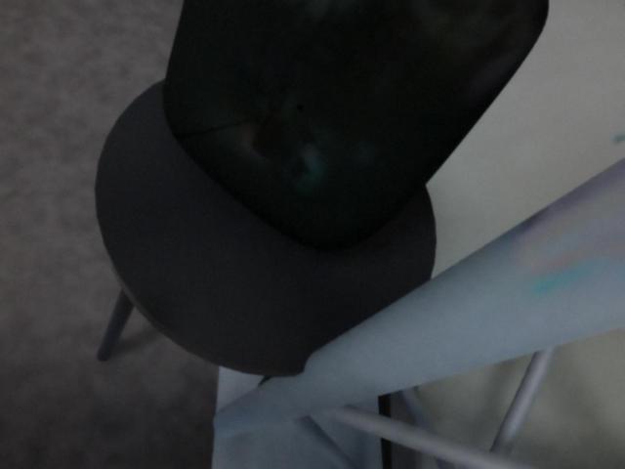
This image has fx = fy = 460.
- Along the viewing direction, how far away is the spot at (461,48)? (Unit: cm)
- The spot at (461,48) has a depth from the camera of 19.5 cm.
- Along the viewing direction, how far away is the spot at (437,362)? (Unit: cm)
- The spot at (437,362) has a depth from the camera of 22.9 cm.
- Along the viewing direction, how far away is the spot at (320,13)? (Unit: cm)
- The spot at (320,13) has a depth from the camera of 20.2 cm.
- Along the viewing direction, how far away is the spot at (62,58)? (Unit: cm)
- The spot at (62,58) has a depth from the camera of 103.0 cm.
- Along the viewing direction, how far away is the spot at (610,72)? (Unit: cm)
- The spot at (610,72) has a depth from the camera of 60.0 cm.
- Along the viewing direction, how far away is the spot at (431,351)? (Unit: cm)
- The spot at (431,351) has a depth from the camera of 22.7 cm.
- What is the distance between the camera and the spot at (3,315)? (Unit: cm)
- The spot at (3,315) appears at a camera distance of 78.2 cm.
